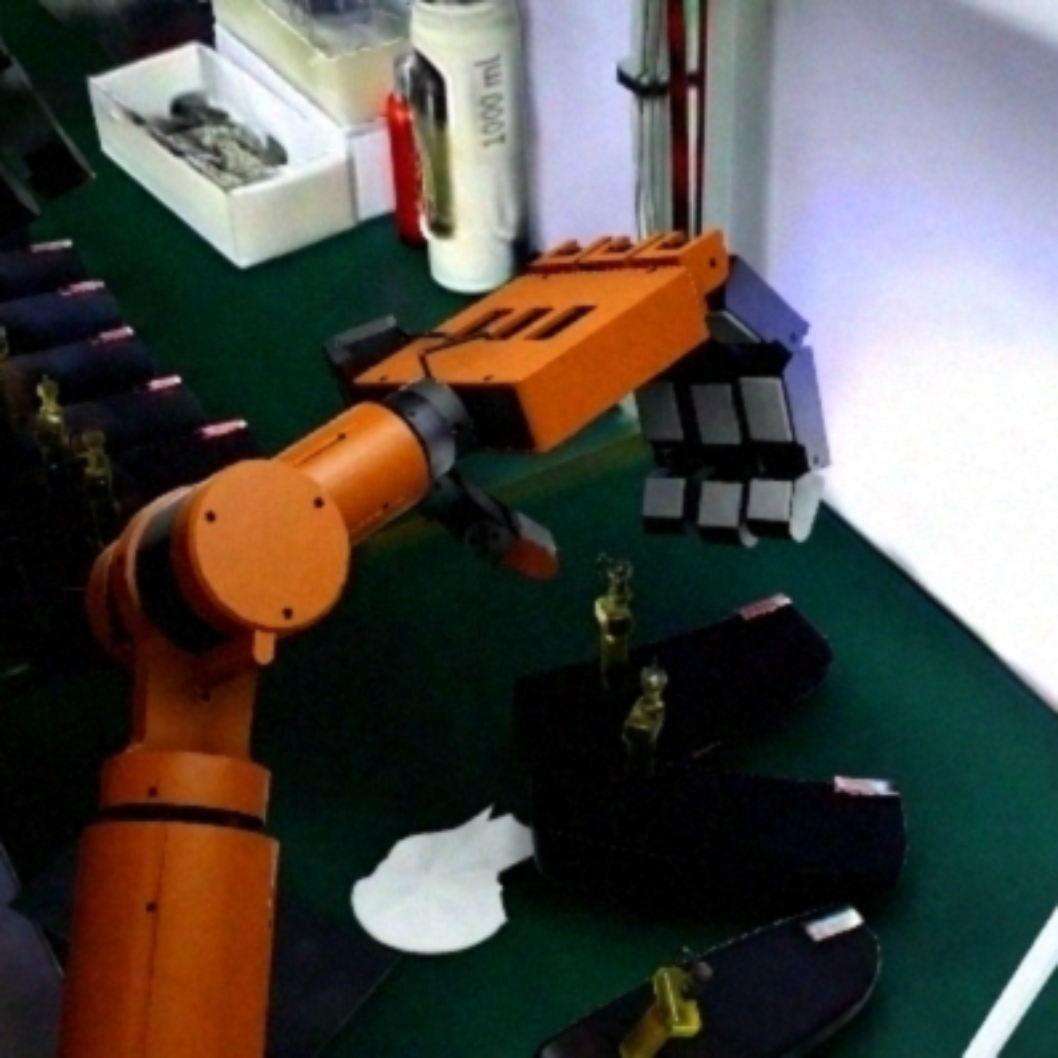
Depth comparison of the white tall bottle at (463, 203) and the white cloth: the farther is the white tall bottle.
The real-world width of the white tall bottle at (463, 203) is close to 0.09 m.
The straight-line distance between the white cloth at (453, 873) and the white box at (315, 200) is 0.69 m.
